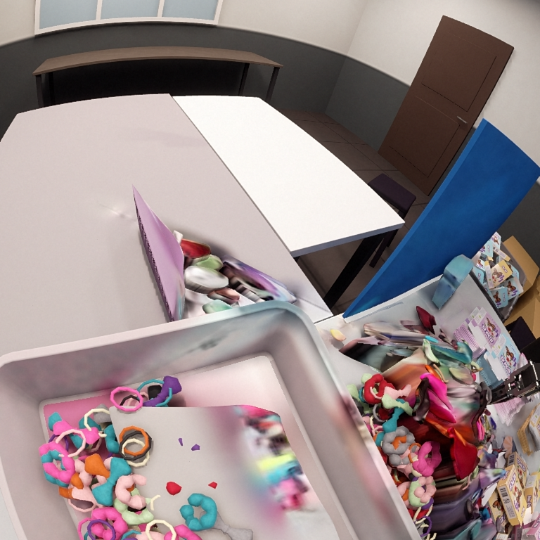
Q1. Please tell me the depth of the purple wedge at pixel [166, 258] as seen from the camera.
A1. Approximately 0.355m.

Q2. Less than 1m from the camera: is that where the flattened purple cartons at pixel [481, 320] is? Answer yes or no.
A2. Yes.

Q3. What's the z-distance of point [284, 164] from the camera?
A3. Approximately 0.778m.

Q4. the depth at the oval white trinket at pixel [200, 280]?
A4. Approximately 0.436m.

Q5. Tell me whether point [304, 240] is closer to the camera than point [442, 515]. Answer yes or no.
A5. No.

